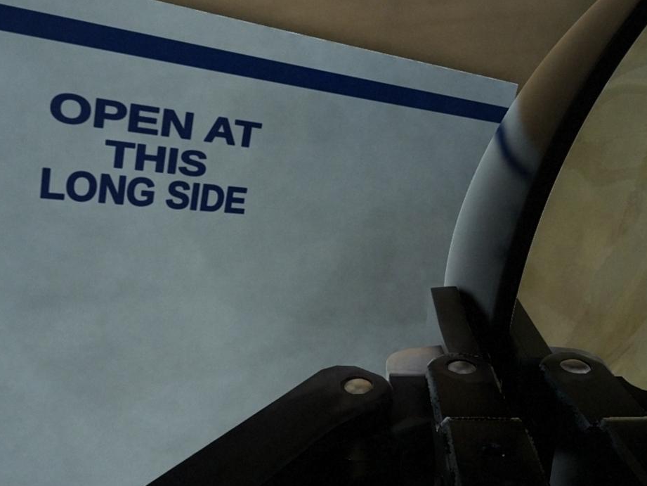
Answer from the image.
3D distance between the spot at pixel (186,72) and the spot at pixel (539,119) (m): 0.108
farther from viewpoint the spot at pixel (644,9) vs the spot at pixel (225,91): spot at pixel (225,91)
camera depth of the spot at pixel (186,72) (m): 0.207
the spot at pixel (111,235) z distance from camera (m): 0.210
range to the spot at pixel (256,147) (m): 0.224
